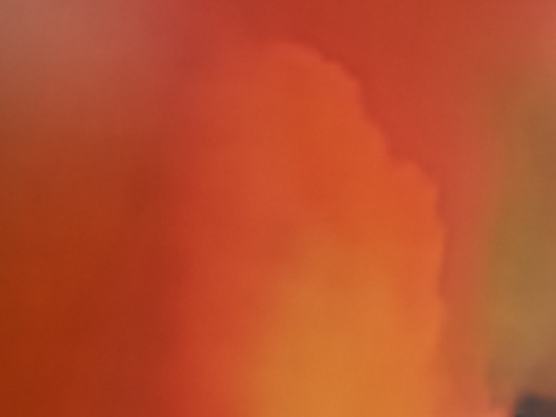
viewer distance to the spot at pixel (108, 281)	21.2 cm.
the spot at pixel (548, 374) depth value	20.6 cm.
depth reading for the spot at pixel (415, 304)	20.8 cm.
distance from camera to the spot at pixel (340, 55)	21.1 cm.
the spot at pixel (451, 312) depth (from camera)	20.8 cm.
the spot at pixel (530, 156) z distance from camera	20.8 cm.
